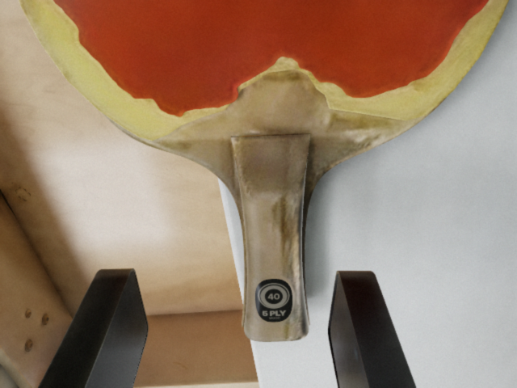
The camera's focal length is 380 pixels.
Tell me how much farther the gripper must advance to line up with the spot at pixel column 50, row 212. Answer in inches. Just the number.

9.6

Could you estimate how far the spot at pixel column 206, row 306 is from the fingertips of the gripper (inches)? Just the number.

14.9

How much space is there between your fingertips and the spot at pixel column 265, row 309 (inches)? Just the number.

3.4

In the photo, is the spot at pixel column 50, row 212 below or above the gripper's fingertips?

above

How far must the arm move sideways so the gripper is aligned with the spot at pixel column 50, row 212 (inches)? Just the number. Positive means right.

-7.9

